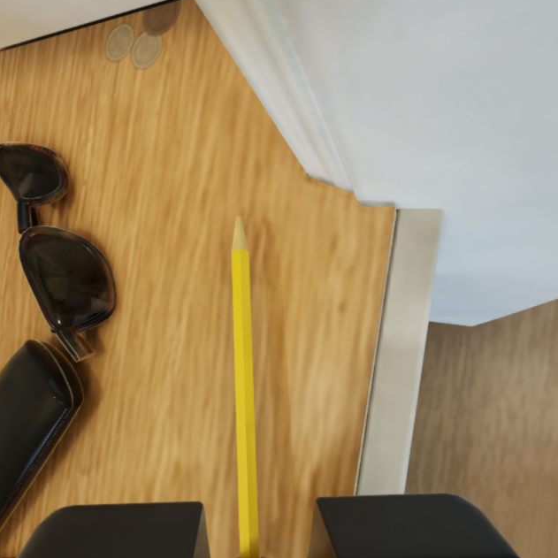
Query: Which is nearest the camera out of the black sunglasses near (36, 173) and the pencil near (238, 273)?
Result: I'd say the pencil.
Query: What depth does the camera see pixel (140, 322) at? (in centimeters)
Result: It's about 18 centimetres away.
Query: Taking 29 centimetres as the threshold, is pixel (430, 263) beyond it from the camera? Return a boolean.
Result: False
